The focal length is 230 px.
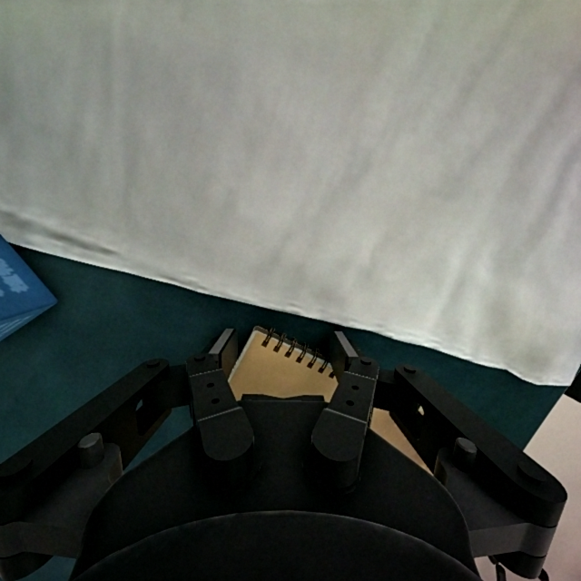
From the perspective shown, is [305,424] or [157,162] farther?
[157,162]

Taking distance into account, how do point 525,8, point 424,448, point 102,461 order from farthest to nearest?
point 525,8 > point 424,448 > point 102,461

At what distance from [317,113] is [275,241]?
7.2cm

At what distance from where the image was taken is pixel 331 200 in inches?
5.29

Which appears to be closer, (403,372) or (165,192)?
(403,372)

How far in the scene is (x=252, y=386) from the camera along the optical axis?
0.496 feet

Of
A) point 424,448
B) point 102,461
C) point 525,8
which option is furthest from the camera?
point 525,8

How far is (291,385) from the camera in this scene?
0.499ft

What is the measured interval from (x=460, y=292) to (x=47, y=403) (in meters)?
0.293

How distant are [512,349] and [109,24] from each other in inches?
11.97

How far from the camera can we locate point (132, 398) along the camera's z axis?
80 mm

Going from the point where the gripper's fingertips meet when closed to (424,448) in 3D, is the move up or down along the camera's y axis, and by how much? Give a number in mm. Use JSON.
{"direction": "down", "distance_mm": 23}

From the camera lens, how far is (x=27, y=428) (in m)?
0.163

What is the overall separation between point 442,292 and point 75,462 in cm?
18.4

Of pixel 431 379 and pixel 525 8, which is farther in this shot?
pixel 525 8

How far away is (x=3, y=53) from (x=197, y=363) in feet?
0.603

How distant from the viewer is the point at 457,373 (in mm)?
166

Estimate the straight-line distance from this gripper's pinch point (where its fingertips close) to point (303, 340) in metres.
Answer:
0.014

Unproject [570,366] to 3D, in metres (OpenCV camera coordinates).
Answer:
(0.203, 0.055, 0.163)

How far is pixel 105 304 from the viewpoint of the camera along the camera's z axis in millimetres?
145

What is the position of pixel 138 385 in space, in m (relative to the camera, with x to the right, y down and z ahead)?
(-0.058, 0.036, 0.085)

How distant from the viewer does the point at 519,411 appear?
0.175 meters

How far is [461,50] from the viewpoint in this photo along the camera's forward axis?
0.392 feet

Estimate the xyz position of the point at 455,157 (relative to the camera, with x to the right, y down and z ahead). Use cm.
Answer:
(9.5, -7.7, 13.0)

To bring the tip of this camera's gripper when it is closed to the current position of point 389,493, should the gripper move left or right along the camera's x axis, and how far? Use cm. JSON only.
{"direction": "right", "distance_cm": 2.7}

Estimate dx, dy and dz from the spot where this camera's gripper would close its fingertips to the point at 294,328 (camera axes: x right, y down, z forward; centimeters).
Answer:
(0.7, -1.1, 0.2)

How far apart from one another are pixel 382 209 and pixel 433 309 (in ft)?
0.242
